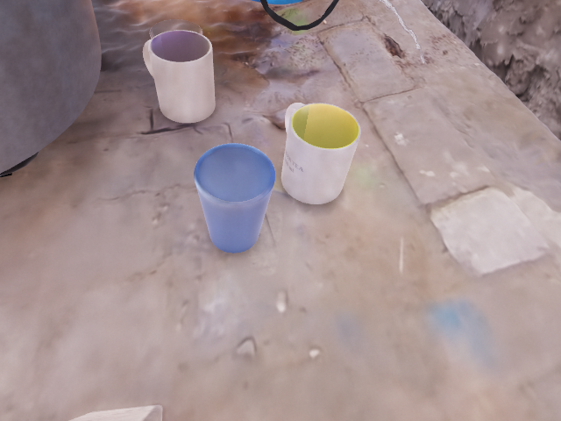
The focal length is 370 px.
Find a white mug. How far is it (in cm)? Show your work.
Pixel: (187, 85)
Endpoints: (176, 29), (181, 122)
Span in pixels = √((181 − 176)² + (122 − 29)²) = 93 px
Actual span ≈ 12.4 cm
Depth = focal length × actual span ÷ span in pixels = 370 × 12.4 ÷ 93 = 49.3 cm
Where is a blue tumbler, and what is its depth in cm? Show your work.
Pixel: (225, 184)
Endpoints: (201, 206), (273, 186)
Span in pixels = √((273 − 201)² + (206 − 186)²) = 75 px
Actual span ≈ 7.2 cm
Depth = focal length × actual span ÷ span in pixels = 370 × 7.2 ÷ 75 = 35.5 cm
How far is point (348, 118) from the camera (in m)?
0.439
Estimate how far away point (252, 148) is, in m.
0.365
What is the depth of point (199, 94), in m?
0.506
